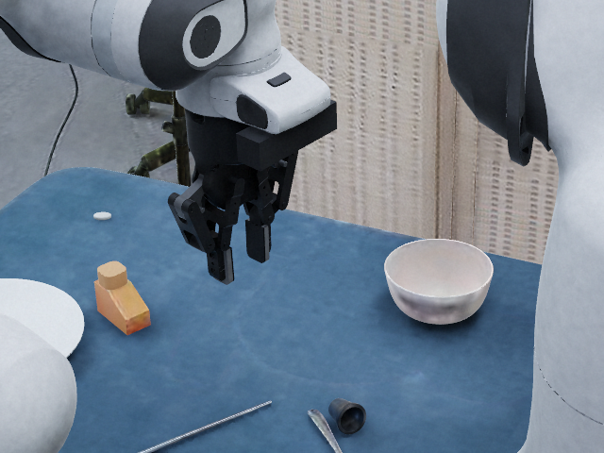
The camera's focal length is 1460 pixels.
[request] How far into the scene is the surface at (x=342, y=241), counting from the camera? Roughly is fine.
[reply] 1.7 metres
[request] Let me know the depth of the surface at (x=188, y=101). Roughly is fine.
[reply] 1.2 metres
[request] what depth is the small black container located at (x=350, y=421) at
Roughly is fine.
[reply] 1.4 metres
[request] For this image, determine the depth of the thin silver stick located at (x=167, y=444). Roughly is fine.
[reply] 1.4 metres
